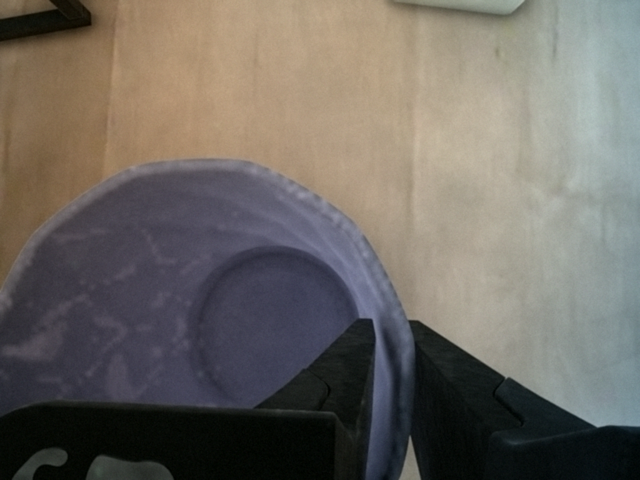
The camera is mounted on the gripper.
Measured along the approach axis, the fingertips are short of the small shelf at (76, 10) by 13 centimeters.
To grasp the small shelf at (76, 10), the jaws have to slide left.
